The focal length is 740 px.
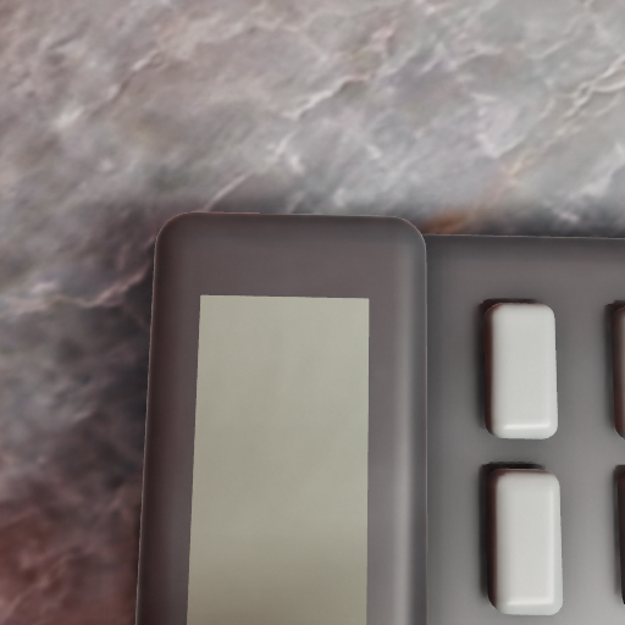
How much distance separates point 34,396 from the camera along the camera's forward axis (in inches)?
4.96

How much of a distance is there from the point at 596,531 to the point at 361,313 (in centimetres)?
4.3

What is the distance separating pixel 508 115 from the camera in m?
0.132

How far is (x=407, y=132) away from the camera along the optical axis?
131 millimetres

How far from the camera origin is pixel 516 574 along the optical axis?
0.093 metres

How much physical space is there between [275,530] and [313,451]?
10 mm

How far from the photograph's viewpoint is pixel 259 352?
0.091m

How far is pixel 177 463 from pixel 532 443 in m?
0.047

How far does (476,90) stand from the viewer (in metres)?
0.132

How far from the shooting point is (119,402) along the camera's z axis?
12.6 cm

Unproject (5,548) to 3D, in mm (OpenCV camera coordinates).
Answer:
(-52, 40, 124)

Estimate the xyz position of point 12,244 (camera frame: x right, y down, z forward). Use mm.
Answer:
(-52, -12, 127)

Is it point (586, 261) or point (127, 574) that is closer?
point (586, 261)

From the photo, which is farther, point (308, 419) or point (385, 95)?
point (385, 95)

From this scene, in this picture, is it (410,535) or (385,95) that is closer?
(410,535)

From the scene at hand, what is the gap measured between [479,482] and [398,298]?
27 mm

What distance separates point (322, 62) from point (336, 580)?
8.8 centimetres

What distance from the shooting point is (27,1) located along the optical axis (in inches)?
5.12

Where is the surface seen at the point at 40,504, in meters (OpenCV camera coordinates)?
(-0.046, 0.032, 0.125)

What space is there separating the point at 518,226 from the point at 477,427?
0.152 ft

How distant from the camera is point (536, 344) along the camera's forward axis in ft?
0.318
